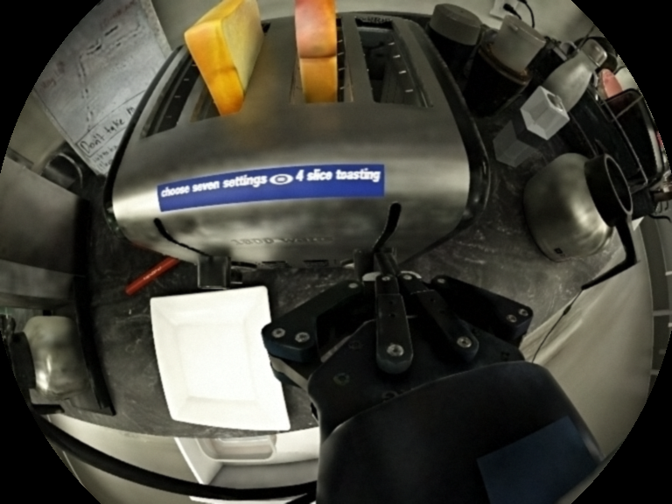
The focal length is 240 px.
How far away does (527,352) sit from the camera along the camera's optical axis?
3.423 ft

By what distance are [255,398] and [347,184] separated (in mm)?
270

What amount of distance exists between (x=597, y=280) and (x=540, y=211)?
0.144 metres

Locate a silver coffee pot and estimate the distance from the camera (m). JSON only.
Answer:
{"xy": [567, 206], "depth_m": 0.205}

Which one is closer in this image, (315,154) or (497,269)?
(315,154)

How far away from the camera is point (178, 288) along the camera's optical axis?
27.8cm

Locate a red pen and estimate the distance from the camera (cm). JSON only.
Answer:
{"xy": [161, 266], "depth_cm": 27.1}

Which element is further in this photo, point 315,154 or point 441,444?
point 315,154

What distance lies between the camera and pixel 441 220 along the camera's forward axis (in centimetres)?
12.4

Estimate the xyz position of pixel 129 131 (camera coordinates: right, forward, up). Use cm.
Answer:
(-16.1, 11.8, 9.4)

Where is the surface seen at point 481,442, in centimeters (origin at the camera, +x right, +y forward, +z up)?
(2.3, 2.3, -3.0)

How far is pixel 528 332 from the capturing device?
264 mm

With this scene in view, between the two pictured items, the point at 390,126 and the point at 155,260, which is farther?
the point at 155,260

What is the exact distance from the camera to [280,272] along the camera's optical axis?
284mm

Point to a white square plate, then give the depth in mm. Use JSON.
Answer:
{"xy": [217, 348], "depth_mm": 254}

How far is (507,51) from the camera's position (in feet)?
0.658

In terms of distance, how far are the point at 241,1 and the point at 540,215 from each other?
423 mm

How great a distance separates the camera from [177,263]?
11.24 inches

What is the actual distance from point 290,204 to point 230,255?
0.324ft

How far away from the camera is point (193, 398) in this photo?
0.780 feet
